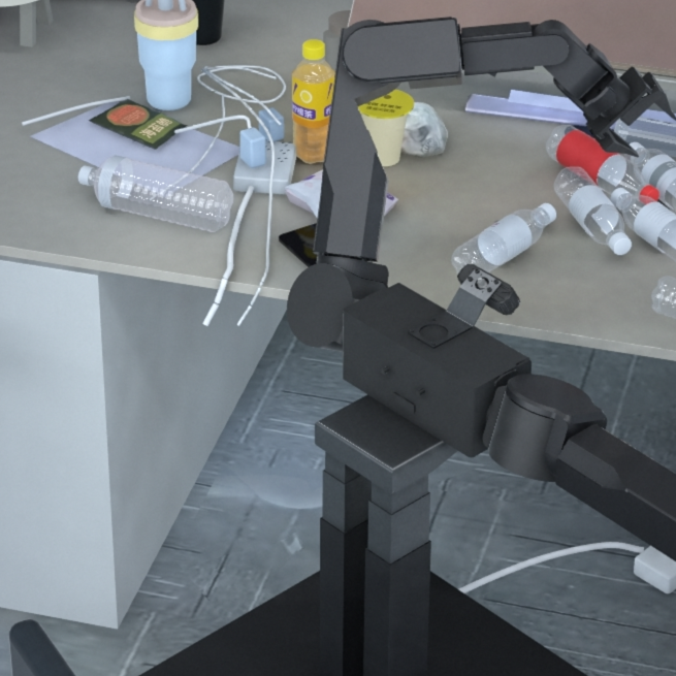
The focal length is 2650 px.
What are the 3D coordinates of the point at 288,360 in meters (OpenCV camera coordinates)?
(-0.096, 0.044, 5.131)

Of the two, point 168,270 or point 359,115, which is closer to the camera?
point 359,115

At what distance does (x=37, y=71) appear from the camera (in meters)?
4.535

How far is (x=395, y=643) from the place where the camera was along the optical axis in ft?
12.365

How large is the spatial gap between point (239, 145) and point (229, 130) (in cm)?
5.1

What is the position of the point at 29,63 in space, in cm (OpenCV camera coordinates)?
(-53.1, -47.2, 455.9)

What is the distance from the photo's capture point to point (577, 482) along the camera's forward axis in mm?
3458

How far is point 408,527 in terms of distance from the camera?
367.1cm

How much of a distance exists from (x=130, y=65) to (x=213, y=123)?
1.135 ft

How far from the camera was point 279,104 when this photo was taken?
4444 millimetres

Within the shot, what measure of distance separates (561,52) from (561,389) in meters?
0.518

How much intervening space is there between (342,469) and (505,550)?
102.7 centimetres

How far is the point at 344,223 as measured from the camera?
3.762 meters

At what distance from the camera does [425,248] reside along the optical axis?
4073mm

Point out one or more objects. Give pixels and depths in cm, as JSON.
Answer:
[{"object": "big clear bottle", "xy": [155, 194], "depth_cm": 409.4}, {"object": "clear water bottle", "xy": [507, 238], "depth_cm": 400.1}, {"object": "lilac strips", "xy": [521, 108], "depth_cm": 440.5}, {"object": "light blue tumbler", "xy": [163, 46], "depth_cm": 434.1}]

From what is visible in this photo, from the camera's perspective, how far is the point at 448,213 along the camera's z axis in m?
4.159

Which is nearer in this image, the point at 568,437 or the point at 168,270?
the point at 568,437
